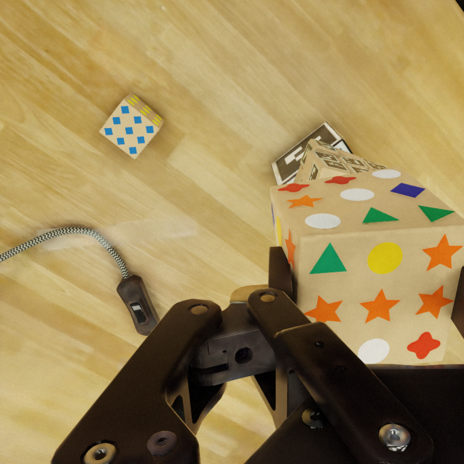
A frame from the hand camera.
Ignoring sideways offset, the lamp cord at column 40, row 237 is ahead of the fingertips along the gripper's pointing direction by 17.2 centimetres.
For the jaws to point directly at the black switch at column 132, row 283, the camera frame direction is down.
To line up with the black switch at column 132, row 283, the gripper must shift left.
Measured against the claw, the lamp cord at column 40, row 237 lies left.
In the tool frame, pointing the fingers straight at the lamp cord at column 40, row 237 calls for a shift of 22.6 centimetres to the left and 5.7 centimetres down.
